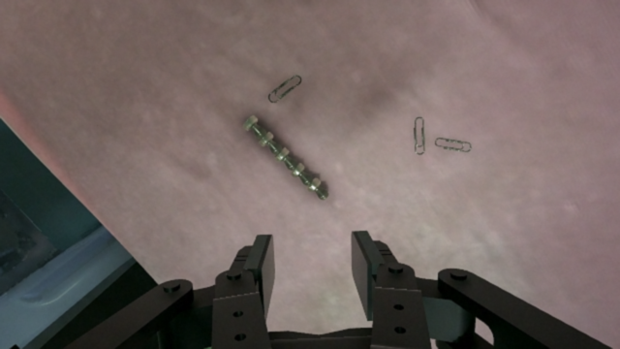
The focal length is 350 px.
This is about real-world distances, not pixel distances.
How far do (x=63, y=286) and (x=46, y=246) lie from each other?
289 millimetres

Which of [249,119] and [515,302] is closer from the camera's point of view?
[515,302]

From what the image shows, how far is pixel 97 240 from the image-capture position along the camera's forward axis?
61.6 cm

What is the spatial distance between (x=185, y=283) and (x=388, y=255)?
0.076 metres

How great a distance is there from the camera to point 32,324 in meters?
0.674

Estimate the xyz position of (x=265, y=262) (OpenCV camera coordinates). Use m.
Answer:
(-0.017, 0.033, 0.132)

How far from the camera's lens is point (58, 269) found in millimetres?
620

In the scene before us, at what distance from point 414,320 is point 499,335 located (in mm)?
27

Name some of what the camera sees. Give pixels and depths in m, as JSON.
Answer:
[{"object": "dark segmented rod", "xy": [305, 178], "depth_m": 0.256}]

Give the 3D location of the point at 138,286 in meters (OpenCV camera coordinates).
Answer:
(-0.217, 0.141, 0.439)

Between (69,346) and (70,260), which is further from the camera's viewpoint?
(70,260)

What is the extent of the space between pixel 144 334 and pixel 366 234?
92mm

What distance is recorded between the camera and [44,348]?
0.299 m

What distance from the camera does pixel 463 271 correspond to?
0.355ft

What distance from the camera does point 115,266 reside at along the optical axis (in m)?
0.655

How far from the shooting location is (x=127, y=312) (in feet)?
0.312

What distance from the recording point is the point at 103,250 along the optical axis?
0.643 metres
